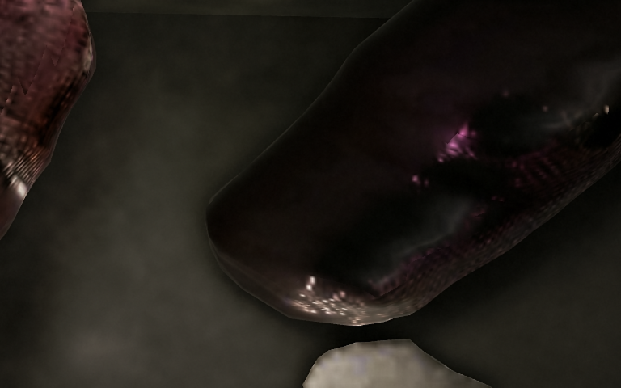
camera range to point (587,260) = 544 mm
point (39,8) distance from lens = 521 mm
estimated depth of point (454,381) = 529 mm
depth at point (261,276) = 519 mm
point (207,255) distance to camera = 552 mm
